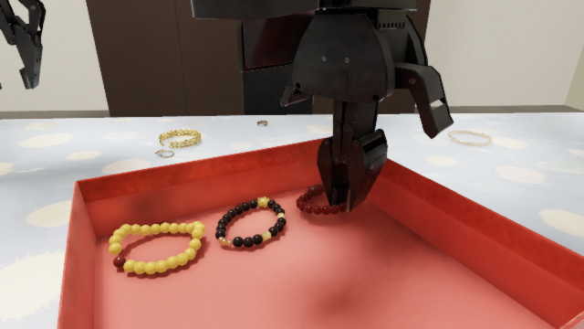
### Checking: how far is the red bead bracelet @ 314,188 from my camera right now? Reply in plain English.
About 0.327 m.

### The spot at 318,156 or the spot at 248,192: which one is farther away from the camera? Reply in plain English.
That's the spot at 248,192.

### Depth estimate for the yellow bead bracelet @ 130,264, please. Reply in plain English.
About 0.231 m from the camera.

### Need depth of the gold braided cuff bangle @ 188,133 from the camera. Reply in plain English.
That's 0.505 m.

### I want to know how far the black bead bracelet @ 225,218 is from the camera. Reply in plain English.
That's 0.285 m.

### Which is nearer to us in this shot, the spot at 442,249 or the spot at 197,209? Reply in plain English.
the spot at 442,249

